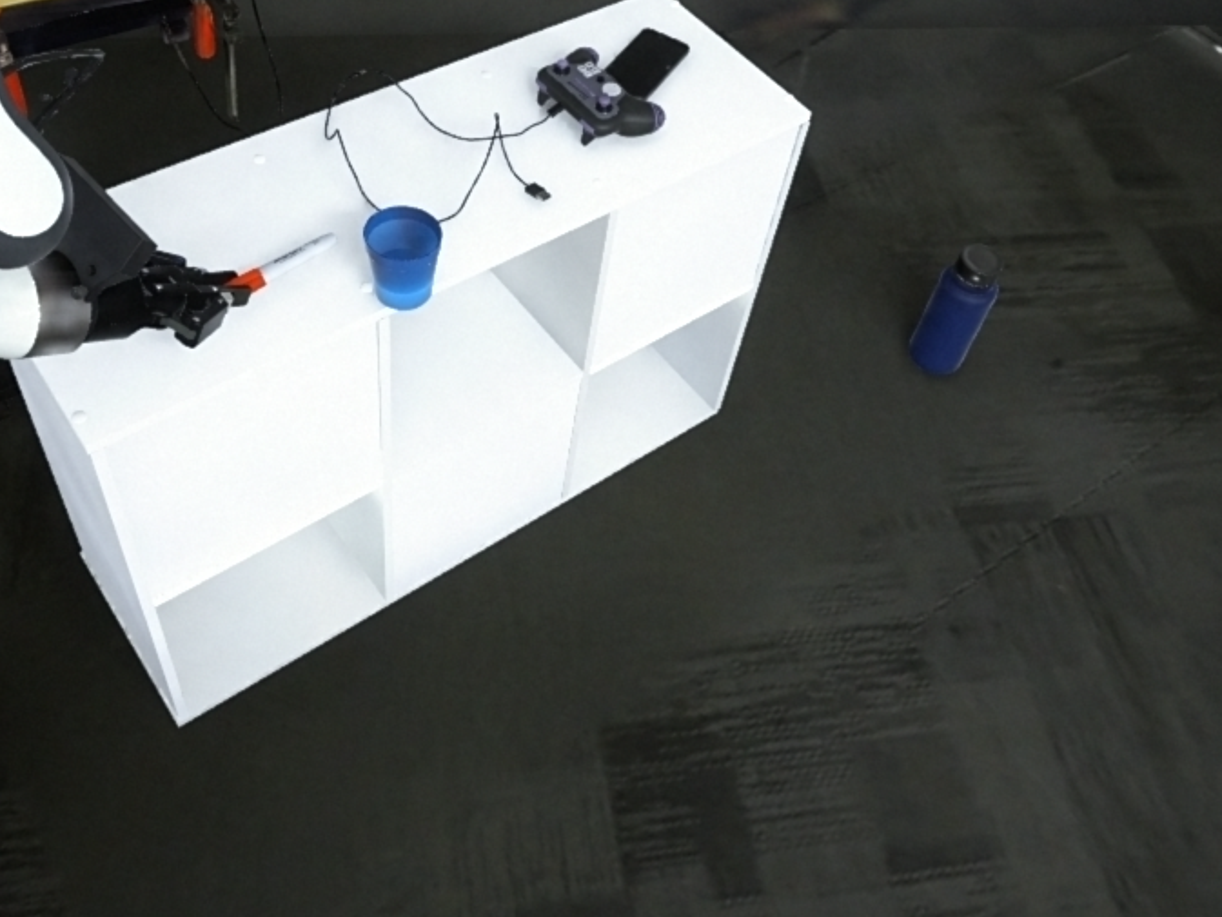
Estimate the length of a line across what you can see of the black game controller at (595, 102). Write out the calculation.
Real size ≈ 13.2 cm
Edge pixels: (551, 65), (635, 137)
Size in pixels = √((635 - 551)² + (137 - 65)²) = 111 px
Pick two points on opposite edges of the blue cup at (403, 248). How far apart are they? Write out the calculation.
Real size ≈ 10.3 cm
Edge pixels: (403, 205), (403, 310)
Size in pixels = 310 - 205 = 105 px
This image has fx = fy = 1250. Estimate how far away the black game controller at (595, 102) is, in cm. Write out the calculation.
Distance = focal length × real size / size in pixels = 1250 × 13.2 / 111 = 148.6 cm
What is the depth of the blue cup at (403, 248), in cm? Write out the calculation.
Distance = focal length × real size / size in pixels = 1250 × 10.3 / 105 = 122.6 cm
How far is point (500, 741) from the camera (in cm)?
160.2
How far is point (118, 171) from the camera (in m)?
2.19
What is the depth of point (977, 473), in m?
1.97
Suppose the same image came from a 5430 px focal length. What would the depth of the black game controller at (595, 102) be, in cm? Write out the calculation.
Distance = focal length × real size / size in pixels = 5430 × 13.2 / 111 = 645.7 cm
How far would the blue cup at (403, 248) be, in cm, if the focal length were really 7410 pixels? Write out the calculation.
Distance = focal length × real size / size in pixels = 7410 × 10.3 / 105 = 726.9 cm
